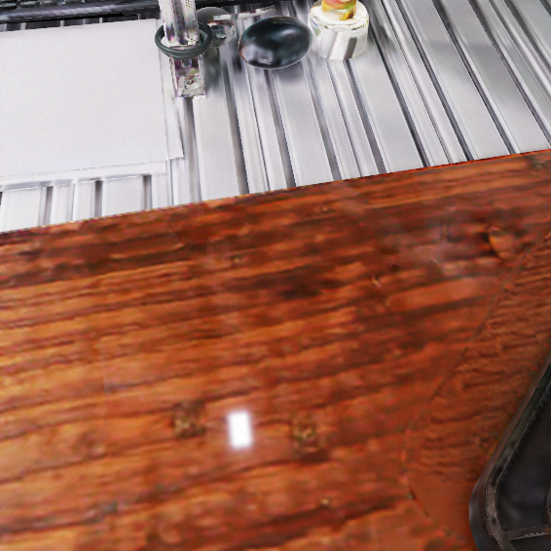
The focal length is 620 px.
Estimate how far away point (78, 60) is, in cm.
60.1
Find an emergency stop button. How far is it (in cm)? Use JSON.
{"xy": [346, 18], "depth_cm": 59.3}
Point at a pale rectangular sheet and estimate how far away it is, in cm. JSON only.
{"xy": [144, 169], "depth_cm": 52.0}
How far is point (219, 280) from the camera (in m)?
0.458
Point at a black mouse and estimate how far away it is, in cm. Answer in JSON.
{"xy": [282, 44], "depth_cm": 57.4}
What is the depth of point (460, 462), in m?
0.381
